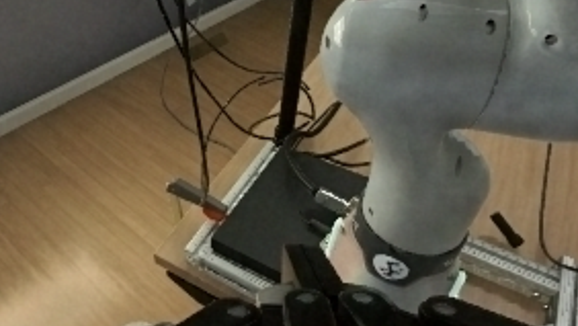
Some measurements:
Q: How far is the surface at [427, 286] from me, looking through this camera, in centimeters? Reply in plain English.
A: Looking through the camera, the surface at [427, 286] is about 55.8 cm away.
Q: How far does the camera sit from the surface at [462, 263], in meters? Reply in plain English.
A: Relative to the camera, the surface at [462, 263] sits at a depth of 0.746 m.
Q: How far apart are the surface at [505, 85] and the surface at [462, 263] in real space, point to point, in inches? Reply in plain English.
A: The real-world distance between the surface at [505, 85] and the surface at [462, 263] is approximately 17.3 in.
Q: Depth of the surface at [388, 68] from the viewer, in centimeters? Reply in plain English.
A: The estimated depth of the surface at [388, 68] from the camera is 37.6 cm.
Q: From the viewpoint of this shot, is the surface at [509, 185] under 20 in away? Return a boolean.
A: False
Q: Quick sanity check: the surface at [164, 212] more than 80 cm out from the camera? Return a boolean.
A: True
